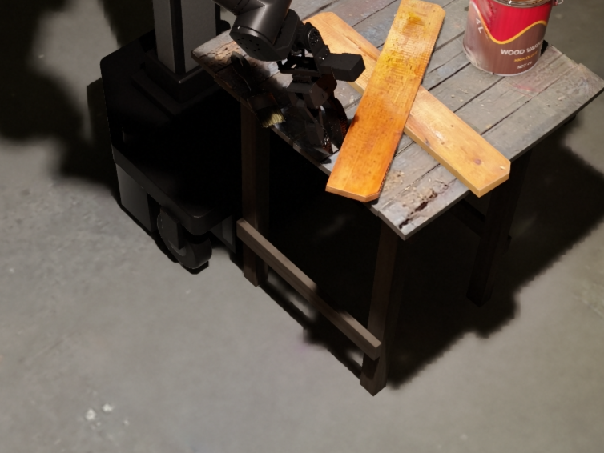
- From the camera's point of view, is the varnish can @ (525,7) or the point at (64,100) farther away?
- The point at (64,100) is further away.
- Estimate the camera's range to the wooden plank @ (409,42). Answer in cm.
- About 243 centimeters.
- Could you work out the distance between the wooden plank @ (409,42) and the varnish can @ (525,7) (cm)?
- approx 26 centimeters
